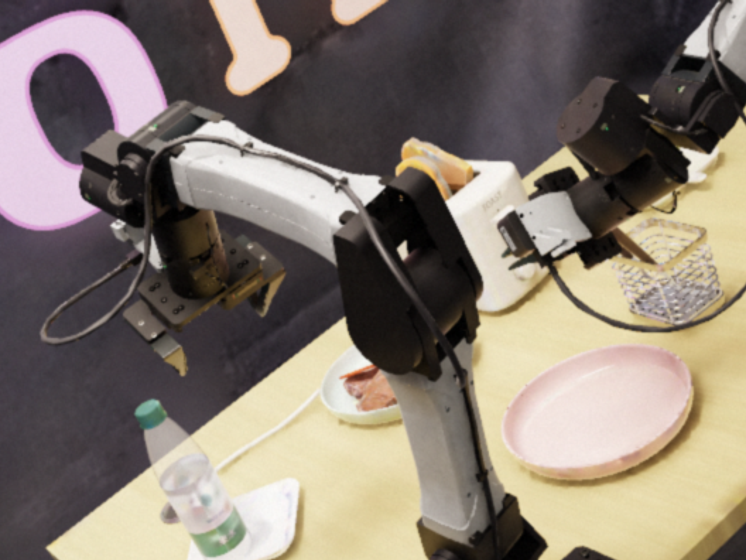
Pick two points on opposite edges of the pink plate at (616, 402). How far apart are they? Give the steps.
True size ~ 20.8 cm
Edges: (505, 444), (692, 381)
Apparent size = sqrt((692 - 505)**2 + (444 - 381)**2) = 197 px
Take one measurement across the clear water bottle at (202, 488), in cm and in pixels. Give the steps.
True size ~ 6.2 cm
Edges: (172, 506), (220, 479)
Apparent size = sqrt((220 - 172)**2 + (506 - 479)**2) = 55 px
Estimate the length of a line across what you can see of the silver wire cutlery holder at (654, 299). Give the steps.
True size ~ 10.8 cm
Edges: (620, 284), (712, 258)
Apparent size = sqrt((712 - 620)**2 + (284 - 258)**2) = 96 px
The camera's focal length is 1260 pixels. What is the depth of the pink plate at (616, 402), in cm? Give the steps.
Distance = focal length * true size / apparent size = 1260 * 20.8 / 197 = 133.0 cm
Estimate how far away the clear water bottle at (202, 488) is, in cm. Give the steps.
Distance = focal length * true size / apparent size = 1260 * 6.2 / 55 = 142.0 cm
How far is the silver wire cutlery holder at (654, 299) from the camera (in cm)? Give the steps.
Distance = focal length * true size / apparent size = 1260 * 10.8 / 96 = 141.8 cm
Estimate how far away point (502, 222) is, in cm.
119.7
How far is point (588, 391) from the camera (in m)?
1.43
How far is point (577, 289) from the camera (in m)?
1.63
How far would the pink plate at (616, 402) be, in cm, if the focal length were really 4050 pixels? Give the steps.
Distance = focal length * true size / apparent size = 4050 * 20.8 / 197 = 427.6 cm
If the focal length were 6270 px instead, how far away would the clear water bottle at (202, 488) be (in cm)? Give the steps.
Distance = focal length * true size / apparent size = 6270 * 6.2 / 55 = 706.8 cm
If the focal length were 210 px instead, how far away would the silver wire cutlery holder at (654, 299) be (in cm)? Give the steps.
Distance = focal length * true size / apparent size = 210 * 10.8 / 96 = 23.6 cm
